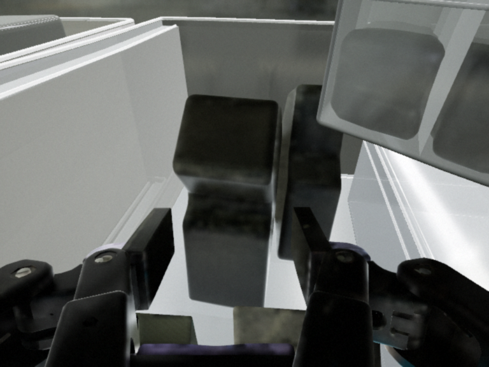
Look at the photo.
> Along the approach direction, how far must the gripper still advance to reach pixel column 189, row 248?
0.5 centimeters
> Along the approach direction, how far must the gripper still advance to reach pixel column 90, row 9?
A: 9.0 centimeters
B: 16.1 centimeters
B
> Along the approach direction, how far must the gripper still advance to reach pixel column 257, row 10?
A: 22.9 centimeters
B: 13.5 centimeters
B
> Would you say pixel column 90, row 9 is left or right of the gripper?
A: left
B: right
A
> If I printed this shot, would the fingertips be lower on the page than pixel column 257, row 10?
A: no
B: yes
B
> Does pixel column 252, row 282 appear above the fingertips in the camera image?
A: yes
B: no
B
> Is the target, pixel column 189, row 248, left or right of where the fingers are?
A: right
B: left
B
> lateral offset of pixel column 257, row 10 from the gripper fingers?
right by 1.6 centimeters
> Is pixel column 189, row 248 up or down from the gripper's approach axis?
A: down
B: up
A
